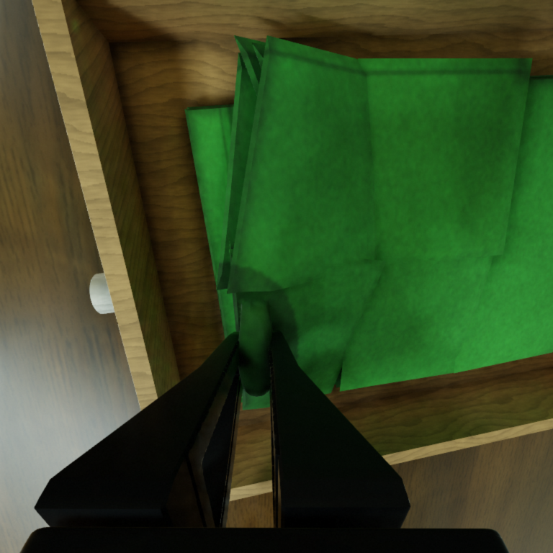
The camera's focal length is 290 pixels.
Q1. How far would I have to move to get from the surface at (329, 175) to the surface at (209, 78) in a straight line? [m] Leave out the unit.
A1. 0.071

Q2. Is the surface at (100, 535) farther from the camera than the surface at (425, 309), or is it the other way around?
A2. surface at (425, 309)

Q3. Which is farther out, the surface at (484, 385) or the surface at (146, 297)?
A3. surface at (484, 385)

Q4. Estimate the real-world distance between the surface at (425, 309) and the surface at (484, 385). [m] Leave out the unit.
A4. 0.094

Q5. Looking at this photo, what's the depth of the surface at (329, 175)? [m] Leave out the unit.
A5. 0.115

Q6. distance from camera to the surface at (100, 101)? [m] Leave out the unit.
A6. 0.104

